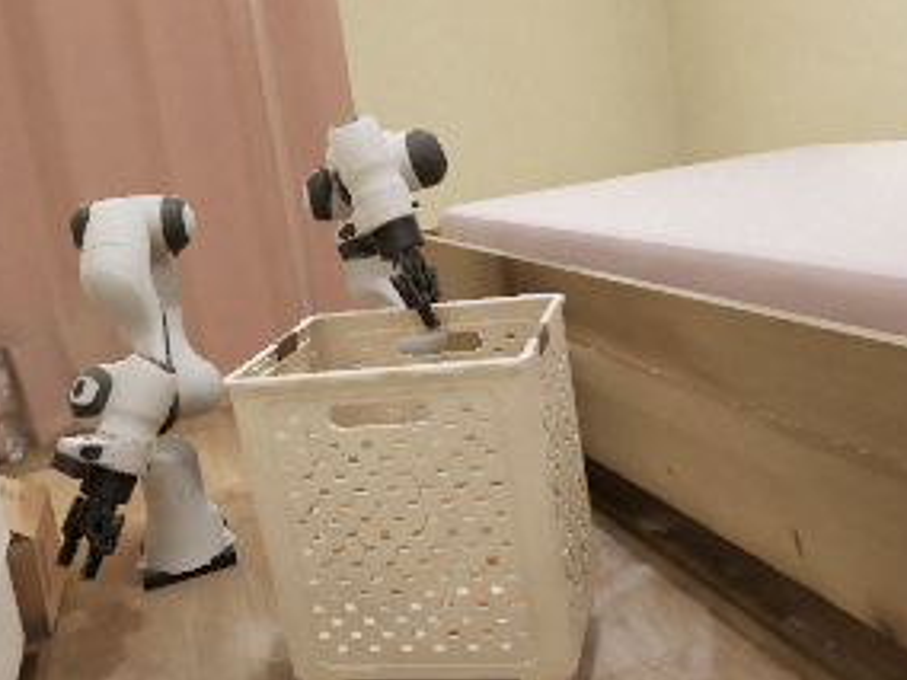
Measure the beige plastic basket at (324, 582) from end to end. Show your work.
Physical size ~ 52.7 cm
Edge pixels: (390, 310), (437, 679)
Size in the image = sqrt((437 - 390)**2 + (679 - 310)**2) = 372 px
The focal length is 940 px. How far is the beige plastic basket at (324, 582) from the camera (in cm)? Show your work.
Depth = focal length * physical size / size in the image = 940 * 52.7 / 372 = 133.2 cm
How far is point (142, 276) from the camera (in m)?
1.627
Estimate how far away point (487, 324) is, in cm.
140.7
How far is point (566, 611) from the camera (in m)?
1.206
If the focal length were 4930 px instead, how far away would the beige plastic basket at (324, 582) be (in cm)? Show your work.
Depth = focal length * physical size / size in the image = 4930 * 52.7 / 372 = 698.4 cm
